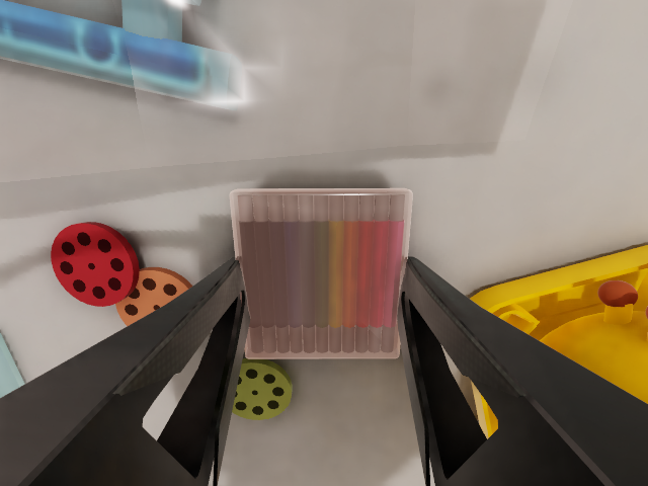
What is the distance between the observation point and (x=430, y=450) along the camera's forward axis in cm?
7.9

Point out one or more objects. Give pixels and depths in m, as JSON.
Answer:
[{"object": "red disc", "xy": [83, 262], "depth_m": 0.100}]

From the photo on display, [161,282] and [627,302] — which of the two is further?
[161,282]

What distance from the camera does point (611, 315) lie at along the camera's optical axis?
0.268ft

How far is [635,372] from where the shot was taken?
2.76 inches

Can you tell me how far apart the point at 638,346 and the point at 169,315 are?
115 mm

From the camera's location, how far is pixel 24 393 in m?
0.04

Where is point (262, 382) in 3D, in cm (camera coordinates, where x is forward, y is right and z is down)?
(11.8, -2.5, 5.7)

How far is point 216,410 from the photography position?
0.08m

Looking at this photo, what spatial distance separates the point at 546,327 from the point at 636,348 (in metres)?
0.04

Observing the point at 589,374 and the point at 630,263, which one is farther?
the point at 630,263

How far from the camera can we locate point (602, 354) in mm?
76

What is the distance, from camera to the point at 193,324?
63mm

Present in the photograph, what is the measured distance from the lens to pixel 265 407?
0.12 meters

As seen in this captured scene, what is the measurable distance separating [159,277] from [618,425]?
11.8 cm

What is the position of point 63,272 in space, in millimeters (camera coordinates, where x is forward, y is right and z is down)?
(102, -93, 11)

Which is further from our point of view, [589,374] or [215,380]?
[215,380]

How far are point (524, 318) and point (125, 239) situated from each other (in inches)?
5.51
